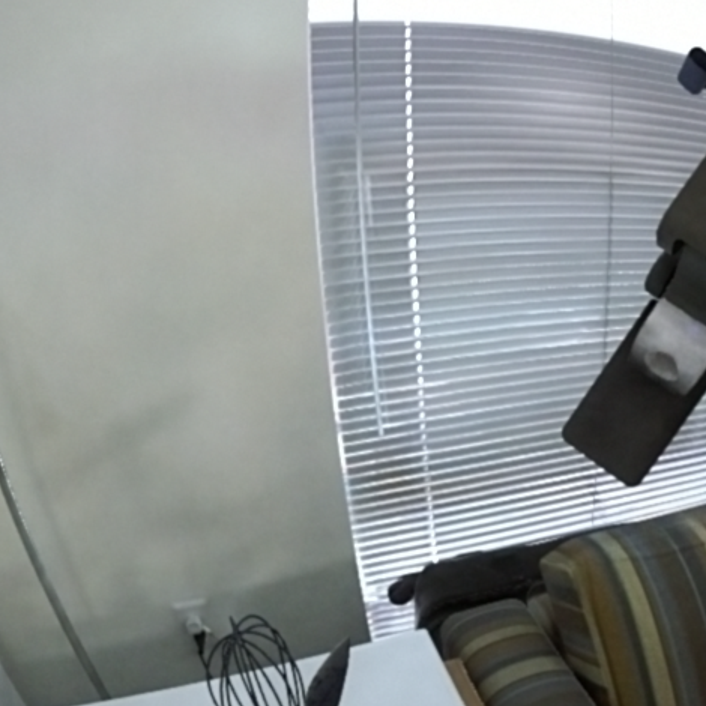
Seen from the camera, of the black whisk at (235, 633) and point (77, 347) the further one is point (77, 347).
The z-distance from the camera to point (116, 126) is 33 inches.
The 3D distance between point (162, 666) and the black whisk at (235, 633) comes to 36 inches.
The distance of point (278, 445) from point (116, 126) is about 22 inches.
The camera depth at point (162, 666) is 41 inches.
Seen from the camera, point (272, 262) lies at a depth of 36 inches.
From the lens, point (238, 223) is about 35 inches away.
